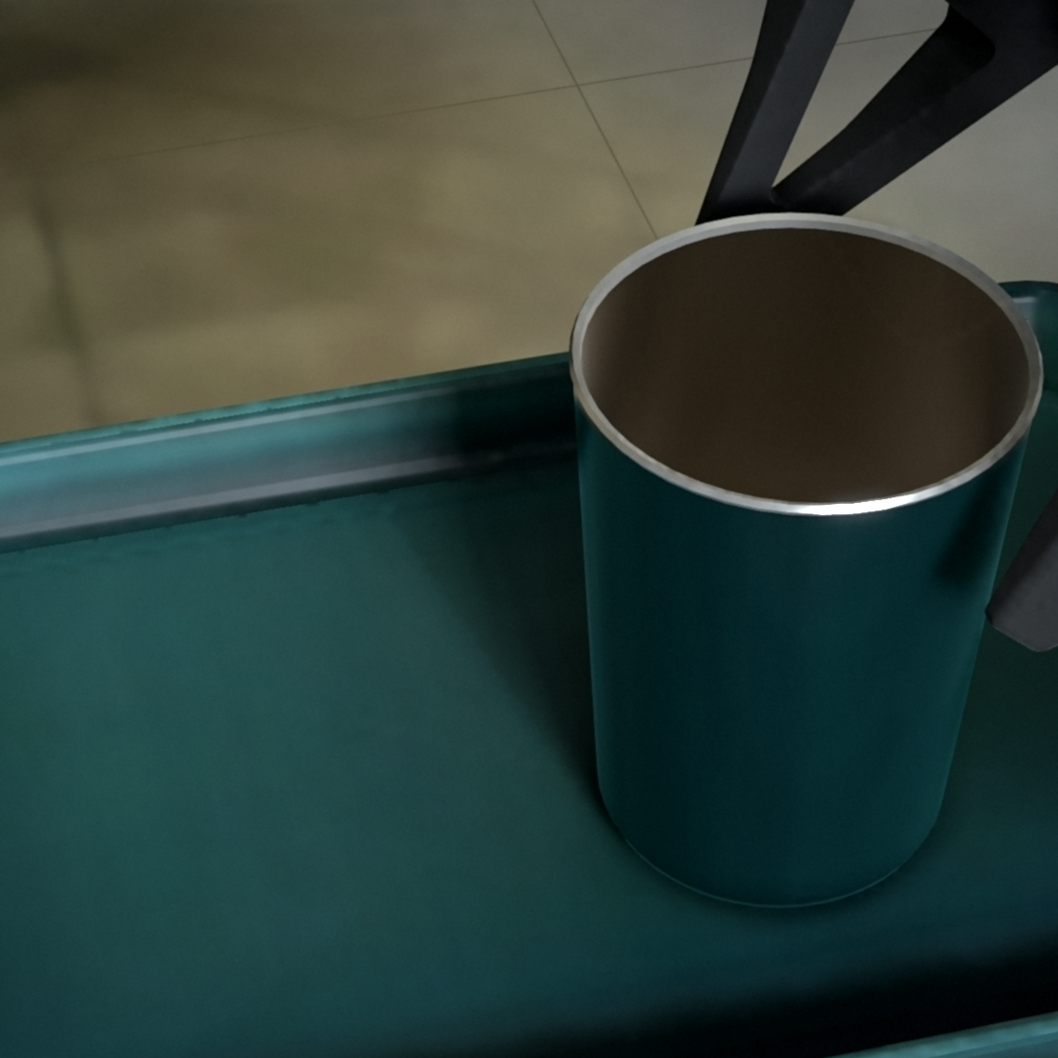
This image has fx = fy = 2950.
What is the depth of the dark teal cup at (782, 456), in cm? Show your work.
True size ≈ 11.8 cm
Opposite edges: (679, 883), (841, 217)
Size in the image = √((841 - 679)² + (883 - 217)²) = 685 px
Distance from the camera = focal length · true size / size in the image = 2950 · 11.8 / 685 = 50.8 cm
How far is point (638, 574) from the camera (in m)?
0.470
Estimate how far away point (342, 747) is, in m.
0.546
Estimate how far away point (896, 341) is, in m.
0.504
